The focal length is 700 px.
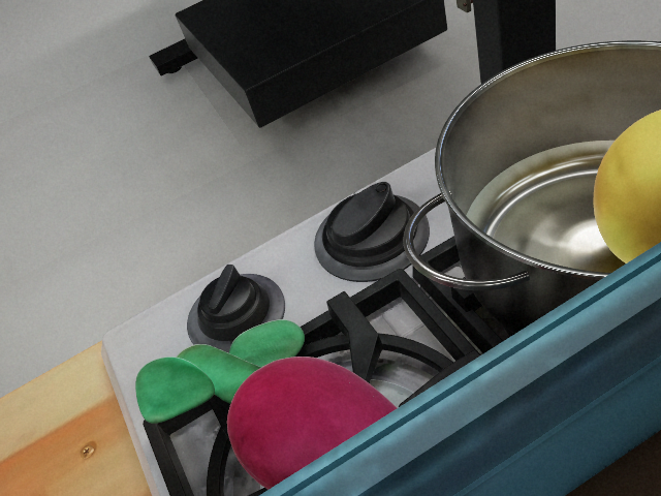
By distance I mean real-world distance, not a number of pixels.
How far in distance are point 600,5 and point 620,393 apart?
5.083 ft

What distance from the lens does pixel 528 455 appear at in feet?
0.424

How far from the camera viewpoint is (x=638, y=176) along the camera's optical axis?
0.249 metres

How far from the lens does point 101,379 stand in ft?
1.185

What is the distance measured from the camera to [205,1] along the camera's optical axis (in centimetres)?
157.5

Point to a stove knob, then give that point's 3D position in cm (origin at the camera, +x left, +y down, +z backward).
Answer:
(363, 243), at (-1.6, -0.2, -34.2)

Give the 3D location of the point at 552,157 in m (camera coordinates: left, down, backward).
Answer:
(-0.105, -0.043, -0.332)

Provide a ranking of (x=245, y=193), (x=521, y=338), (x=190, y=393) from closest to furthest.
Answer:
(x=521, y=338), (x=190, y=393), (x=245, y=193)

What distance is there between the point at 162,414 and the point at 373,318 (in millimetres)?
116

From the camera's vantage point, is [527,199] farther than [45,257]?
No

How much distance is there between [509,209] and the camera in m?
0.324

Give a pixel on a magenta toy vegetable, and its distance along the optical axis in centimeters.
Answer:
[263, 410], 23.6 centimeters

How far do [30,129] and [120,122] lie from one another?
0.249 meters

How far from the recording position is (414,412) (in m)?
0.115

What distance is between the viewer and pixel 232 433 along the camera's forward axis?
0.242 m

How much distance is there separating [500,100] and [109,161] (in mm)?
1345

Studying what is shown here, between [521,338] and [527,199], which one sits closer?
[521,338]

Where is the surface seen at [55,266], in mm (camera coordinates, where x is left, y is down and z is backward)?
(522, 34, -1329)

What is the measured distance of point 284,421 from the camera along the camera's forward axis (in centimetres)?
23.2
